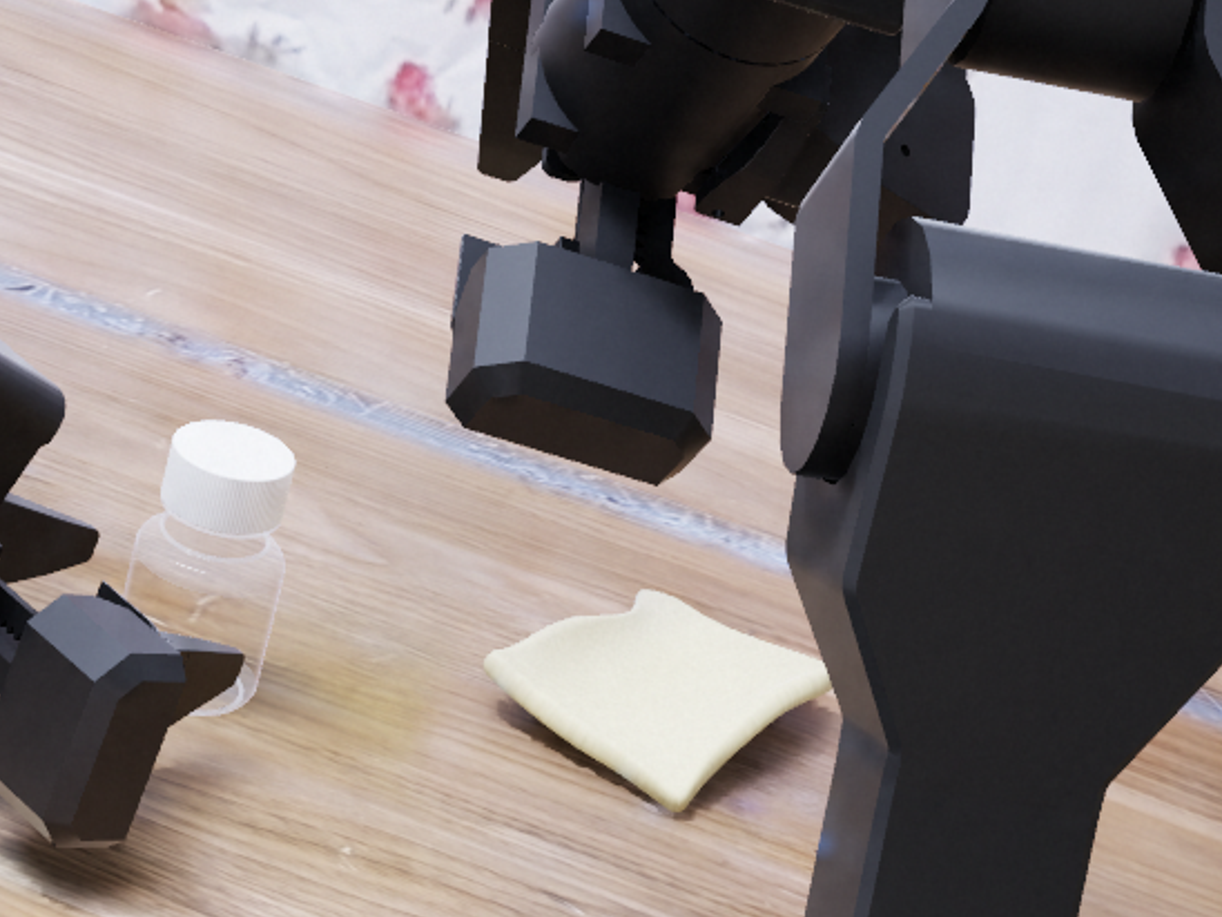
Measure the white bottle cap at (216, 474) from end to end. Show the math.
Actual span: about 3.7 cm
Opposite edges: (167, 463), (289, 492)
Apparent span = sqrt((289 - 167)^2 + (492 - 463)^2) = 125 px
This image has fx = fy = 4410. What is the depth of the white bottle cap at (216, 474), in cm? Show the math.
Distance = focal length * actual span / apparent span = 4410 * 3.7 / 125 = 130.5 cm
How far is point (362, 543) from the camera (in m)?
1.453
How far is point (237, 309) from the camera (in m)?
1.592
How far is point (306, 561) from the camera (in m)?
1.433
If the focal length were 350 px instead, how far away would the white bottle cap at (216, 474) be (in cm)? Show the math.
Distance = focal length * actual span / apparent span = 350 * 3.7 / 125 = 10.4 cm
